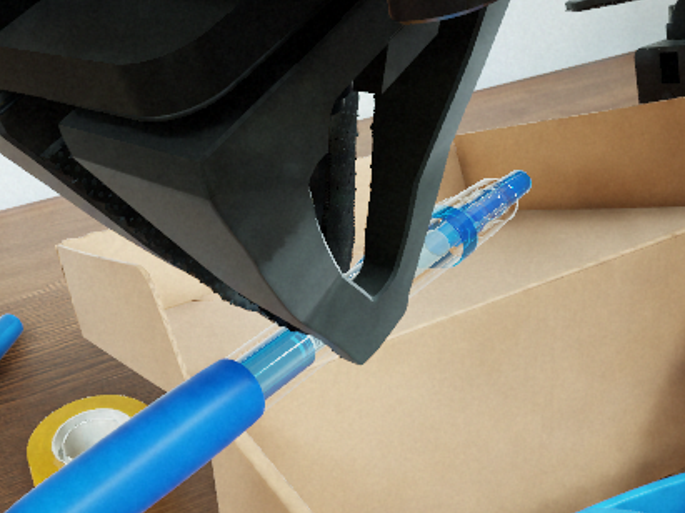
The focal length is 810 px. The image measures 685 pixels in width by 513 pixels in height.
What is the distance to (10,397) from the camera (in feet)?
1.197

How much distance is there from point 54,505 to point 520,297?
0.174 metres

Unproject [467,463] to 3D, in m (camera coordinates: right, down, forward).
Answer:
(0.035, 0.063, 0.261)

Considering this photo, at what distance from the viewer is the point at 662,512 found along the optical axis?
286 mm

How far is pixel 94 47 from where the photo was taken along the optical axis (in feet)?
0.211

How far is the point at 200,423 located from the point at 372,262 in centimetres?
3.9

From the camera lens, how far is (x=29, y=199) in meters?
0.573

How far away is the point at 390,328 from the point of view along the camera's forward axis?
140 millimetres

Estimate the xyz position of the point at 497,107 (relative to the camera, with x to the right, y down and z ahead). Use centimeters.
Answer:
(11.9, -12.2, 70.6)

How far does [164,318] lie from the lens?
0.644 feet

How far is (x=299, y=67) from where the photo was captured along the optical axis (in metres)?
0.071

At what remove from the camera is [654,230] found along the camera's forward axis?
11.19 inches

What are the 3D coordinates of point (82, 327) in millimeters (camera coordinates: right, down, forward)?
(-103, 28, 309)

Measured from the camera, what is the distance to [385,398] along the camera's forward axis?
0.233 m
